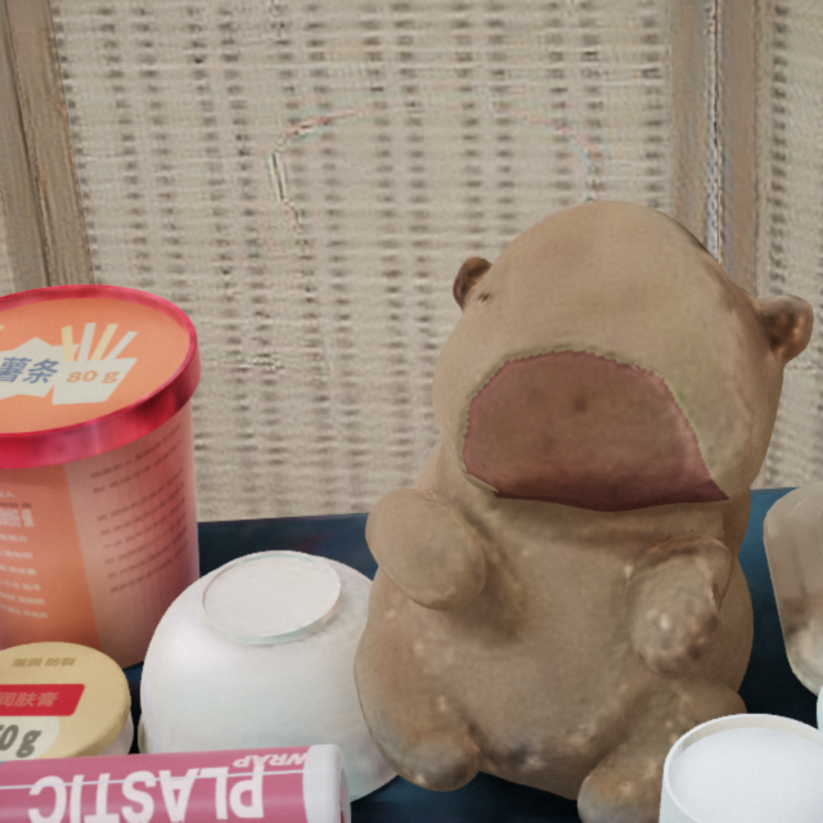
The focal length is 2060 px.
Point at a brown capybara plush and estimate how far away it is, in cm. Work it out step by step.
Position in the image: (526, 560)
Endpoints: (527, 785), (627, 202)
Size in the image = √((627 - 527)² + (785 - 202)²) = 592 px
Physical size ≈ 19.5 cm
Distance = focal length · physical size / size in the image = 2060 · 19.5 / 592 = 67.9 cm
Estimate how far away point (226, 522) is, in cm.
88.4
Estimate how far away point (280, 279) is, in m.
1.479
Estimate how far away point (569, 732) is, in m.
0.661
